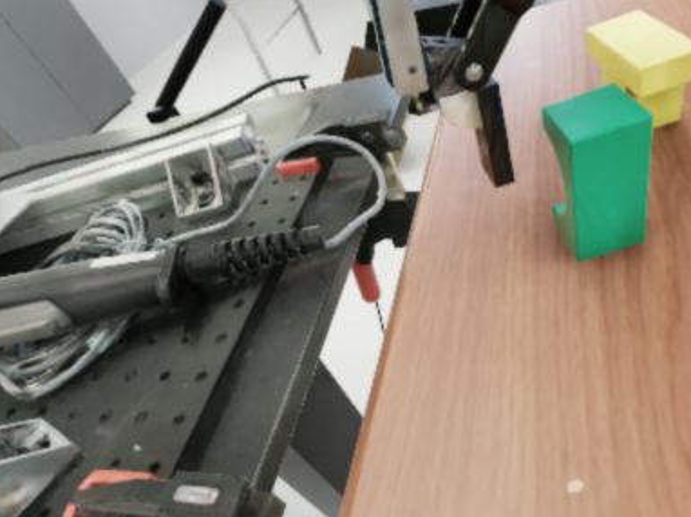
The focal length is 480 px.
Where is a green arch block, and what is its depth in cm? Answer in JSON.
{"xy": [577, 127], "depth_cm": 17.0}
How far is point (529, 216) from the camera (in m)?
0.236
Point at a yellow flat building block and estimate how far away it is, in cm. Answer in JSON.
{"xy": [643, 44], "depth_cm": 22.7}
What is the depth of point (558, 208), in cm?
21.7
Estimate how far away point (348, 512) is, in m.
0.162
